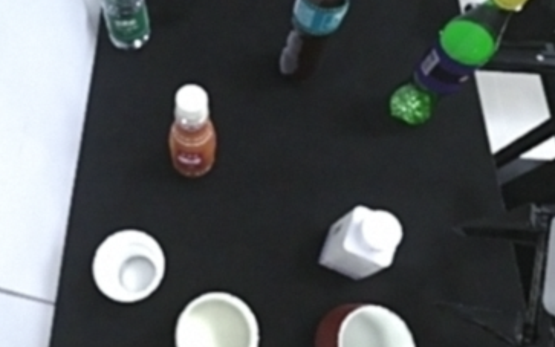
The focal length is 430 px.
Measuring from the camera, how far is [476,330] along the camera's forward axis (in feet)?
1.894

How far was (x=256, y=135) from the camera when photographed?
0.624 m

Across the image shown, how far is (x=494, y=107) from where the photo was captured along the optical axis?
65.96 inches

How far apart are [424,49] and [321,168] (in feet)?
0.912

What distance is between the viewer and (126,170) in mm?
568

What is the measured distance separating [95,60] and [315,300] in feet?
1.557

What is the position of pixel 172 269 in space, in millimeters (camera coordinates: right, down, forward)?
(-141, 125, 531)

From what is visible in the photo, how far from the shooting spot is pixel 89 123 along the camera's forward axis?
0.584 meters

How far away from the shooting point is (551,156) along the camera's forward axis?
163.6 cm

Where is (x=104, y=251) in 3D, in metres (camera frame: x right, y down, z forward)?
(-0.197, 0.088, 0.449)

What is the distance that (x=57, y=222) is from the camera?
490 mm

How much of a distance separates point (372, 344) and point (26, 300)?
0.403m

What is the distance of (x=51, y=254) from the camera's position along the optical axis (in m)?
0.471

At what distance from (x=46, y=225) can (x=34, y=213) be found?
4.1cm
